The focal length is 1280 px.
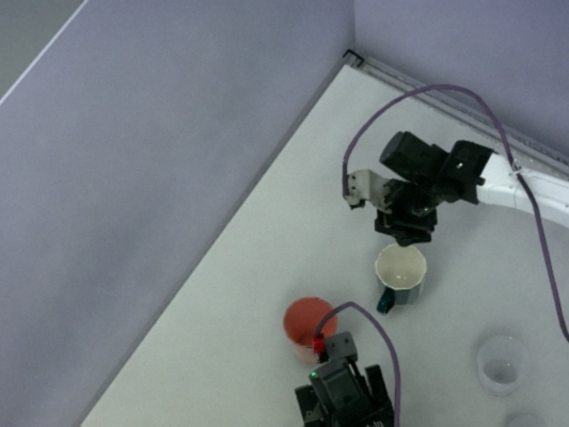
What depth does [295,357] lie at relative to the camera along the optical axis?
7.183ft

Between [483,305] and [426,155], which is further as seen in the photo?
[483,305]

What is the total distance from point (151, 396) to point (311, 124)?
1.926 ft

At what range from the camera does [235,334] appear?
87.14 inches

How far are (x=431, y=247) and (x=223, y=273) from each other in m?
0.369

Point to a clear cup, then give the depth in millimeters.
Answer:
[500,378], 2142 millimeters

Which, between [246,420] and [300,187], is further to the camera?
[300,187]

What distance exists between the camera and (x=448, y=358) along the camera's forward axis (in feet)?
7.126

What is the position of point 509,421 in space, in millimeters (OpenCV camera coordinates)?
(371, 342, 2119)

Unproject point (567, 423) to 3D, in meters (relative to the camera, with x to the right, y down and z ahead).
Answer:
(0.464, 0.344, 2.112)

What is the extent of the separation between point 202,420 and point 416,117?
68.4cm

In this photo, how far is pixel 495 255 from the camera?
2247 millimetres

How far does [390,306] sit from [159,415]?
0.429m

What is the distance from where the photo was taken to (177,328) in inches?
87.60

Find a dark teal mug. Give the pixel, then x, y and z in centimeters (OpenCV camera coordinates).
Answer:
(395, 281), at (19.3, 11.8, 222.9)

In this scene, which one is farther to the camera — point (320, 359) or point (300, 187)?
point (300, 187)

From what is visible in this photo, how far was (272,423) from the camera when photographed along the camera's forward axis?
214.2cm

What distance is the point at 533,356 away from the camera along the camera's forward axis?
7.101ft

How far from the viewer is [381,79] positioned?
242.9 centimetres
